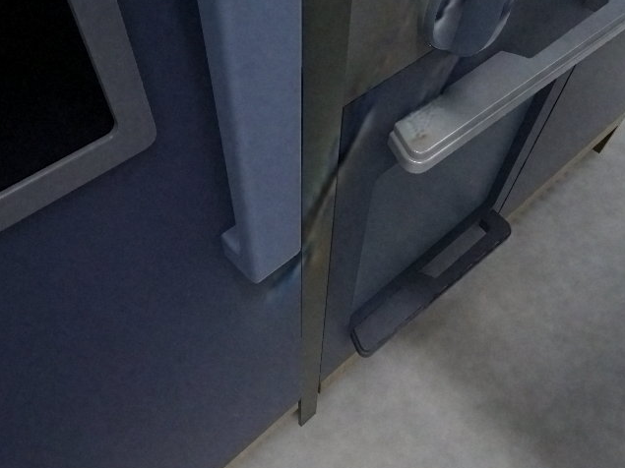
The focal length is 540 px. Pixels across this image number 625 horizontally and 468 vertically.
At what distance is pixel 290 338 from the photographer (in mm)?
422

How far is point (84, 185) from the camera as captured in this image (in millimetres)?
177

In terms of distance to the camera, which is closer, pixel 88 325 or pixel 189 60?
pixel 189 60

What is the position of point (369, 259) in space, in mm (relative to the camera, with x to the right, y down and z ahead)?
(50, 22, 472)

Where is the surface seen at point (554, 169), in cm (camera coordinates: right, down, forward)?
(33.5, -8.9, 74.5)

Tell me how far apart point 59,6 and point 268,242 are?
120 mm

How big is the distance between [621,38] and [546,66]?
10.78 inches

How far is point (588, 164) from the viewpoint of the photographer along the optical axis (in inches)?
36.60

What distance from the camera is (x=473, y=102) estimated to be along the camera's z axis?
1.048 feet

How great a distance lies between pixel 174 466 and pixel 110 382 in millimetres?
190

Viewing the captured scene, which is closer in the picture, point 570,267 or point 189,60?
point 189,60

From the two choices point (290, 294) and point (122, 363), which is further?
point (290, 294)

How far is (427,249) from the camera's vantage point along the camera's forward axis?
1.936 feet

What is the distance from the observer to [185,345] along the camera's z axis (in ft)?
0.992

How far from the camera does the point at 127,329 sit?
0.250 metres

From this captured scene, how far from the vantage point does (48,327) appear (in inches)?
8.27

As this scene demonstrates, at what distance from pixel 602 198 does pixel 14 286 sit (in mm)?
917
